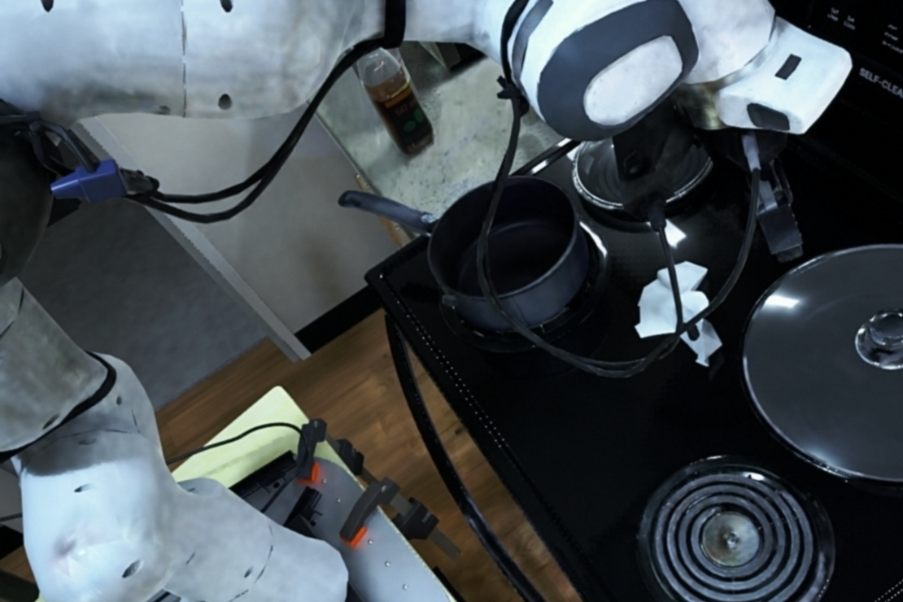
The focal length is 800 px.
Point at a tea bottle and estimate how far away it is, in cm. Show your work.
Pixel: (403, 130)
Opposite edges: (376, 111), (413, 91)
Size in pixels = sqrt((413 - 376)^2 + (111 - 91)^2) = 42 px
Physical size: about 6.7 cm
Depth = focal length * physical size / size in pixels = 800 * 6.7 / 42 = 127.6 cm
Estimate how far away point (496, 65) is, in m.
1.409
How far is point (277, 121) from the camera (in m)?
1.861
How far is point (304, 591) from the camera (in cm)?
86.6
